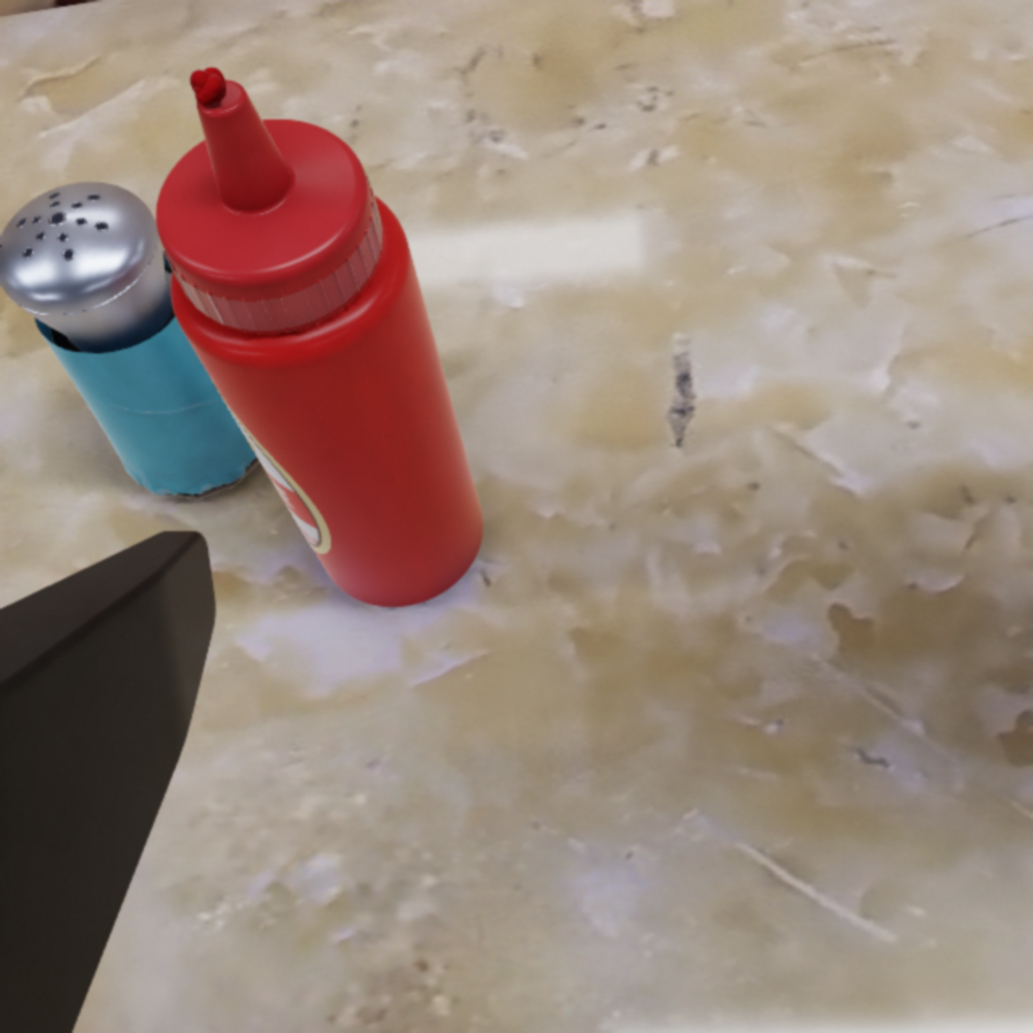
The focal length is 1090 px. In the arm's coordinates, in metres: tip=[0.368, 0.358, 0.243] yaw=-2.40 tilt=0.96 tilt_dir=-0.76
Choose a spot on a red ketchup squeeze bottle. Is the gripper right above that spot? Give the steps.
Red ketchup squeeze bottle: pixel (360, 393)
Going straight down, the gripper lands at: (639, 874)
Offset right in the picture ~ -0.049 m
Offset up in the picture ~ 0.074 m
Picture right, in the arm's axes = (cos(yaw), sin(yaw)) = (cos(-2.40), sin(-2.40)) = (-0.737, -0.675)
Picture up, in the arm's axes = (-sin(yaw), cos(yaw)) = (0.675, -0.737)
Move = offset right * picture right + offset up * picture up = -0.049 * (-0.737, -0.675) + 0.074 * (0.675, -0.737) = (0.086, -0.021) m
Goal = tip + move = (0.368, 0.358) + (0.086, -0.021) = (0.454, 0.337) m
Length of the move = sqrt(0.086**2 + (-0.021)**2) = 0.089 m
Lined up (within 0.02 m)? 0.089 >= 0.02, so no
